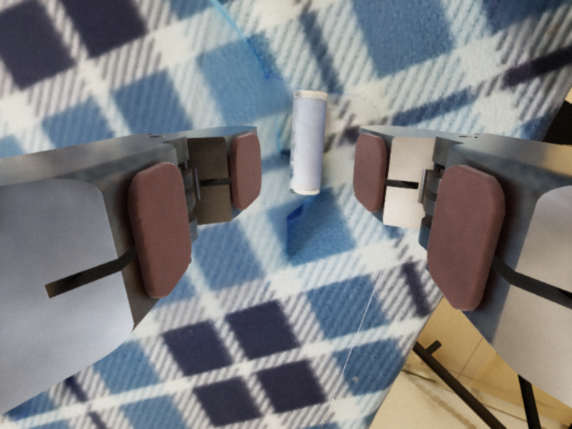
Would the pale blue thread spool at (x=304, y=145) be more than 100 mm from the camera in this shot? Yes
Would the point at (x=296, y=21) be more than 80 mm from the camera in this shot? Yes
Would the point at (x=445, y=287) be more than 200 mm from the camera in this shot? No
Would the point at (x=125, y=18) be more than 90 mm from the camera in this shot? Yes
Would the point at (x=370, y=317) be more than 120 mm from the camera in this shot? Yes
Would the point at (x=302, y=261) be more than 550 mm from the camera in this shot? No
